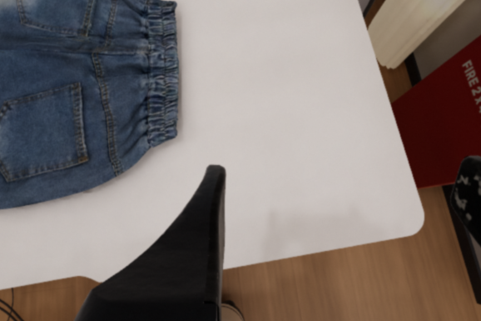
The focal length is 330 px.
**Question:** gripper has to go right for the spot at (x=242, y=243)? Yes or no?
**Answer:** No.

**Question:** gripper has to go right for the spot at (x=34, y=178)? Yes or no?
**Answer:** No.

**Question:** gripper has to go right for the spot at (x=144, y=208)? Yes or no?
**Answer:** No.

**Question:** Distance from the jaw tips to the spot at (x=34, y=178) along the approach axis, in mm? Tell me briefly.
**Answer:** 268 mm from the fingertips.

